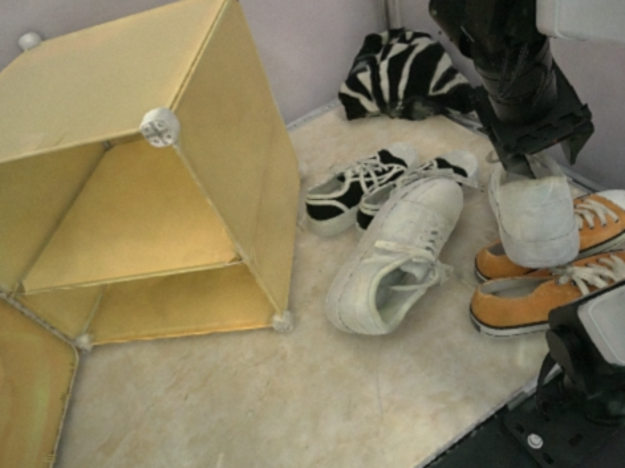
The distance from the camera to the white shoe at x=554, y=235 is 448 millimeters.
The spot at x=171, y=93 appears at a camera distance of 397 millimeters.
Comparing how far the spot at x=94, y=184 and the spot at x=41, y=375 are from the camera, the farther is the spot at x=94, y=184.
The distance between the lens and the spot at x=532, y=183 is 435 millimeters.
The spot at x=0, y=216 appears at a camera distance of 578 millimeters.
